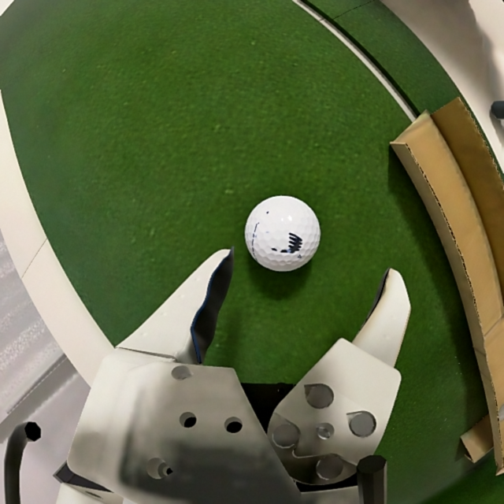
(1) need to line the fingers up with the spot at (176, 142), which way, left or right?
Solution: left
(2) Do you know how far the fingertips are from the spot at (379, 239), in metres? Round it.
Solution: 0.09
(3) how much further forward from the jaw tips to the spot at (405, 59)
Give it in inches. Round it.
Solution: 5
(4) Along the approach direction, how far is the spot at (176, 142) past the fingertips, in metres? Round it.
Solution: 0.08
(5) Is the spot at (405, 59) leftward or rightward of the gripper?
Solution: right
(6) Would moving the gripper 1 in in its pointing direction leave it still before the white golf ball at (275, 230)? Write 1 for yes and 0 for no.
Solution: 0
